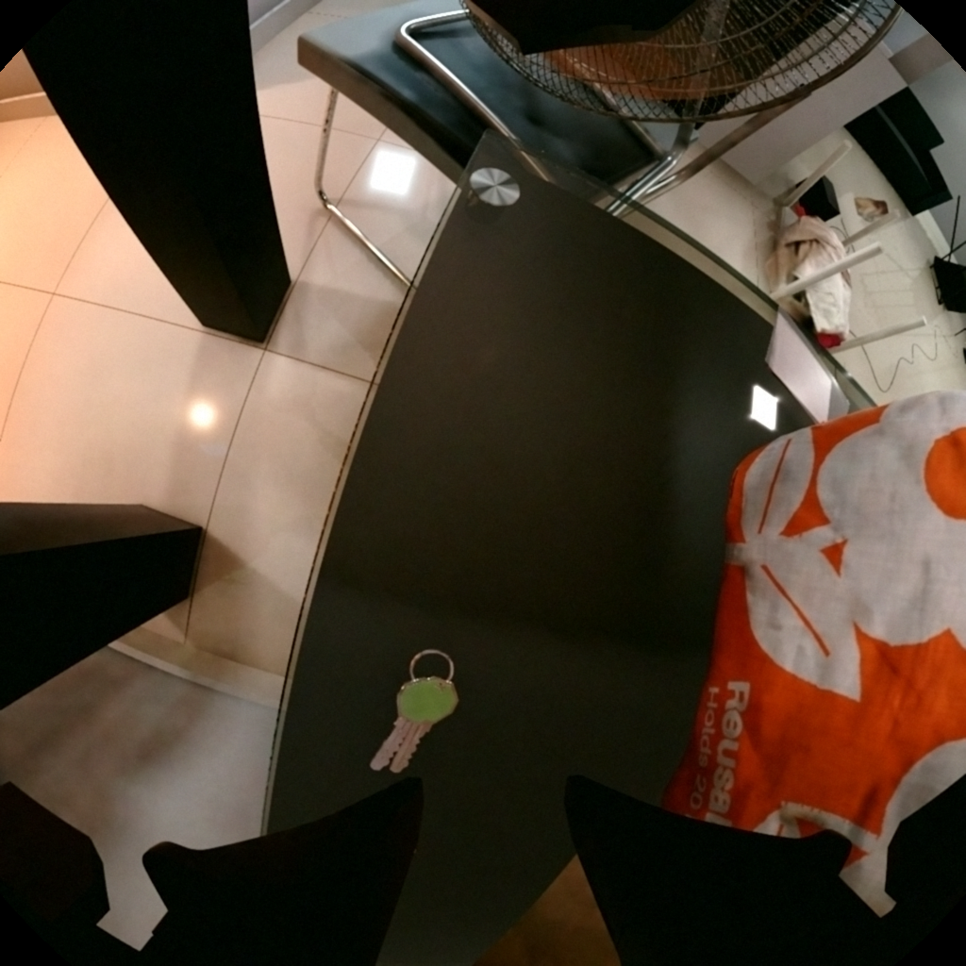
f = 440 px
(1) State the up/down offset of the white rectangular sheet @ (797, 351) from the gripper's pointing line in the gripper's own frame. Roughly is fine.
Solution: Looks like 20 centimetres up.
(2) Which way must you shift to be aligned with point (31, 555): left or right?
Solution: Left, no doubt.
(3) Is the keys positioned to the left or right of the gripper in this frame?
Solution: Left!
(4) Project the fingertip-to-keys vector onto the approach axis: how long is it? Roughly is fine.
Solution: 8 centimetres forward.
